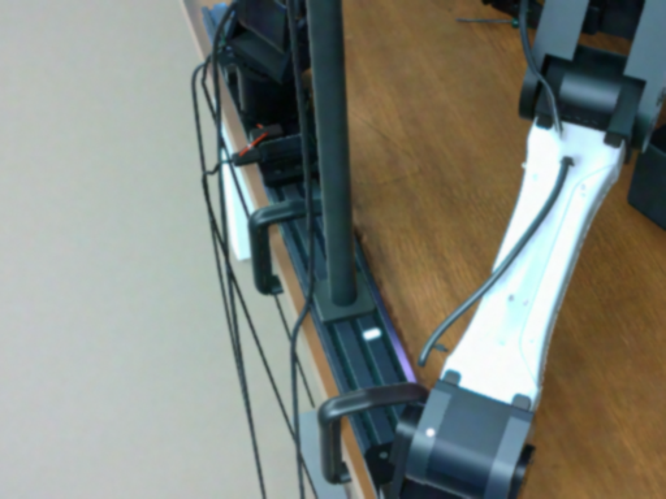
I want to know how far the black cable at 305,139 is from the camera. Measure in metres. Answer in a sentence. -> Measured from the camera, the black cable at 305,139 is 0.906 m away.
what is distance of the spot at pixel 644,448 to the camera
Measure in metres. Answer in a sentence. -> From the viewpoint of this photo, the spot at pixel 644,448 is 0.949 m away.
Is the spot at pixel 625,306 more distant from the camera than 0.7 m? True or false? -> true
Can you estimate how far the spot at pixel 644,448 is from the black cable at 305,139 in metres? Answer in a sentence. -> The estimated distance from the spot at pixel 644,448 to the black cable at 305,139 is 0.364 m.
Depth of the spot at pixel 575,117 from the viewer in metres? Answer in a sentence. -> From the viewpoint of this photo, the spot at pixel 575,117 is 0.810 m away.
